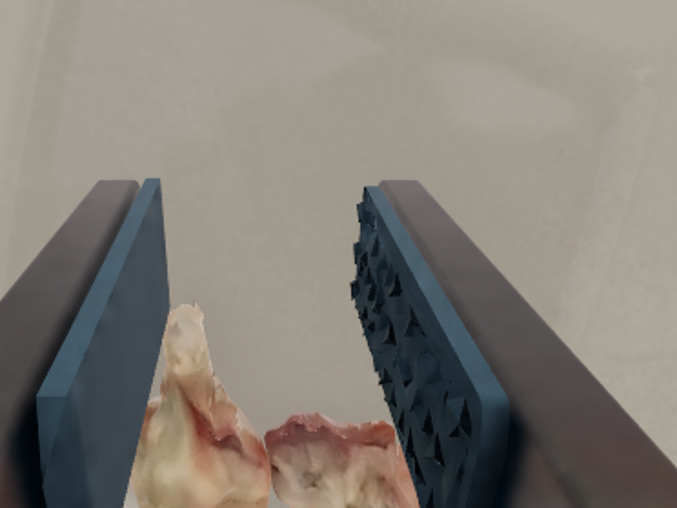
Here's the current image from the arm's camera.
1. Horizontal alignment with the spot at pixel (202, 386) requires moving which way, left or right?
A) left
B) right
A) left
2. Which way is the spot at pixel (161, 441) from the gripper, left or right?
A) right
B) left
B) left
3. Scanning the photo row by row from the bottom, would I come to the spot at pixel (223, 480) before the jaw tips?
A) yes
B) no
A) yes
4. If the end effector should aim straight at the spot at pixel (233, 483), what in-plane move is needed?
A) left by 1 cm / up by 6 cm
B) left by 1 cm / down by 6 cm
B) left by 1 cm / down by 6 cm
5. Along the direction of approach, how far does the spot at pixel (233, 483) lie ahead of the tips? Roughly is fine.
2 cm
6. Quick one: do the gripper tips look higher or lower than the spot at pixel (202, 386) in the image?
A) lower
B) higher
B) higher
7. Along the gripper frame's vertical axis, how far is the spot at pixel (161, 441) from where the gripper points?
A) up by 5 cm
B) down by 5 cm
B) down by 5 cm
